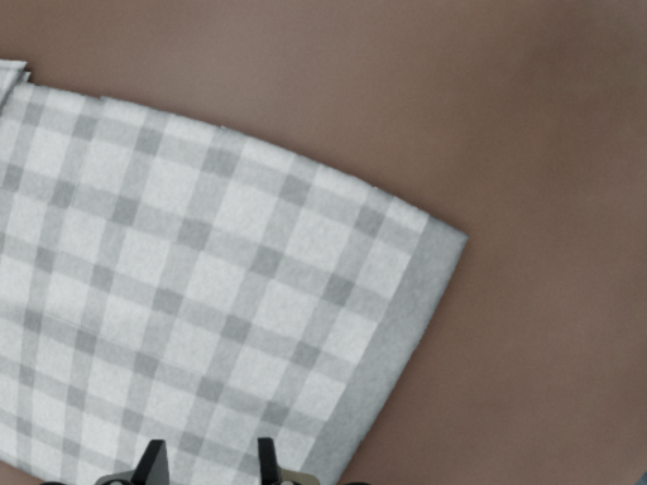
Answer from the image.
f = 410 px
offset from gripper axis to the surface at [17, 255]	Left 12.8 cm; up 8.7 cm
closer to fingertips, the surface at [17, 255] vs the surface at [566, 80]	The surface at [17, 255]
